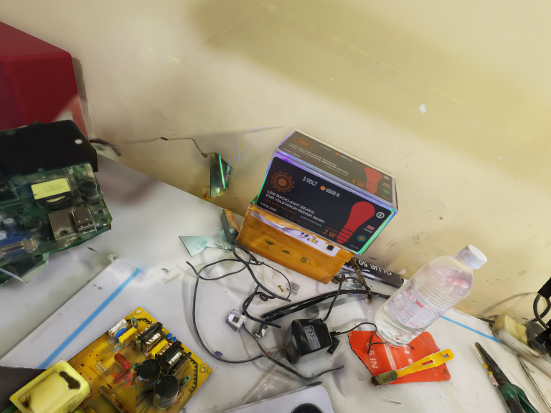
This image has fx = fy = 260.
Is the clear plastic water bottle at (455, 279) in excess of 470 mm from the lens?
no
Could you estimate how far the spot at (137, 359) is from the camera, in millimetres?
around 312 mm
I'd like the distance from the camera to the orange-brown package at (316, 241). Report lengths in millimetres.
around 401 mm
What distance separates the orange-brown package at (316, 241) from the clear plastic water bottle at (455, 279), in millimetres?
around 193 mm
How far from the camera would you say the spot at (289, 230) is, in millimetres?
around 403 mm
